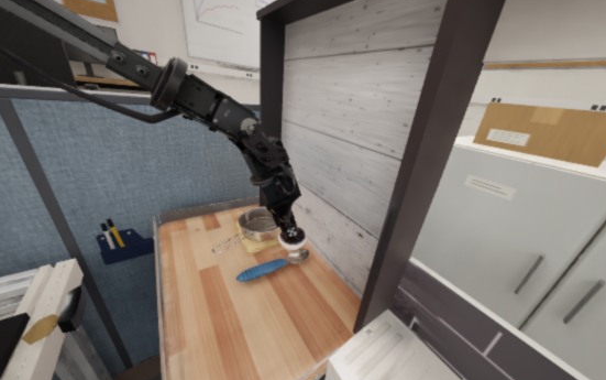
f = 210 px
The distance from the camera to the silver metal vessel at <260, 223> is 48.7 centimeters.
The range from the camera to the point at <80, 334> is 43.1 centimeters.
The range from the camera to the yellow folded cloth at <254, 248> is 41.1 centimeters.
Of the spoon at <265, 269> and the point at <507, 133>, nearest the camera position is the spoon at <265, 269>.
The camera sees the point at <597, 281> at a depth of 43.6 centimeters.
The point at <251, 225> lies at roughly 47.7 centimeters from the camera.
